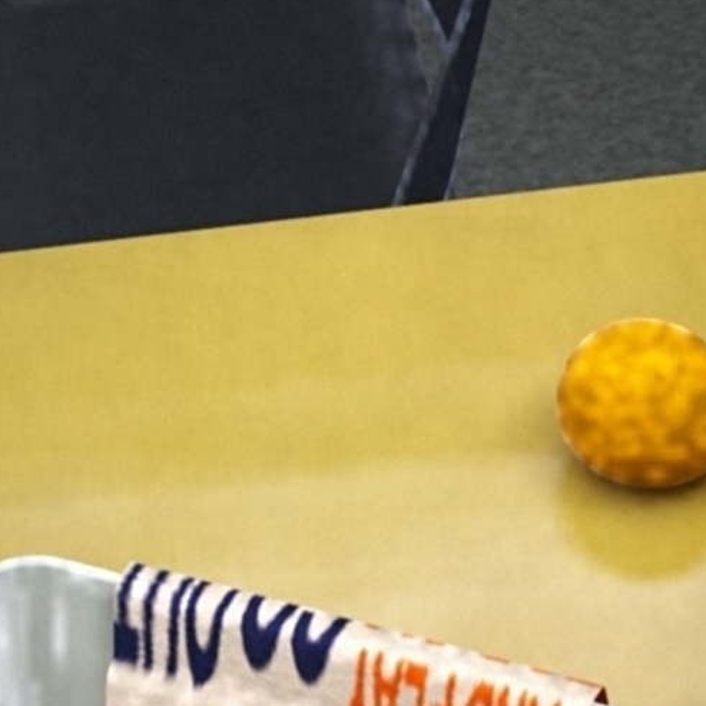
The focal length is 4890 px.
<question>What depth would a depth sensor at the camera report for the orange fruit located at (643, 375)?</question>
<answer>By my estimate, the orange fruit located at (643, 375) is 1.99 meters from the camera.</answer>
<question>Who's farther from the camera here, the spot at (288, 208) or the spot at (660, 186)?</question>
<answer>Of the spot at (288, 208) and the spot at (660, 186), the camera is farther from the spot at (288, 208).</answer>
<question>i need the depth for the spot at (265, 113)</question>
<answer>Relative to the camera, the spot at (265, 113) sits at a depth of 2.70 meters.</answer>
